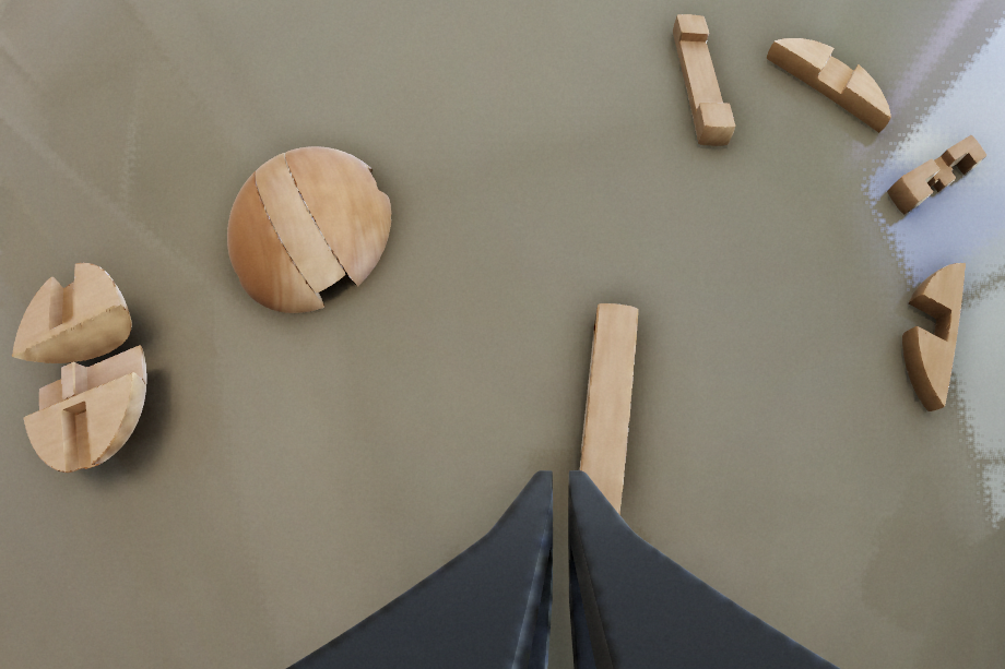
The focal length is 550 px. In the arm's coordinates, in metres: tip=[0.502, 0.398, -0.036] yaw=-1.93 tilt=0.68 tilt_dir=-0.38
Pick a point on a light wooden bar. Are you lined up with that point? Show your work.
Light wooden bar: pixel (613, 392)
Going straight down, the gripper lands at: (557, 493)
Offset right in the image ~ 0.014 m
Offset up in the image ~ 0.026 m
Image right, in the arm's axes = (cos(yaw), sin(yaw)) = (cos(-1.93), sin(-1.93)) = (-0.352, -0.936)
Image up, in the arm's axes = (-sin(yaw), cos(yaw)) = (0.936, -0.352)
Move = offset right * image right + offset up * image up = 0.014 * (-0.352, -0.936) + 0.026 * (0.936, -0.352) = (0.019, -0.022) m
Goal = tip + move = (0.502, 0.398) + (0.019, -0.022) = (0.521, 0.376) m
Length of the move = sqrt(0.019**2 + (-0.022)**2) = 0.029 m
Lined up (within 0.02 m)? 0.029 >= 0.02, so no
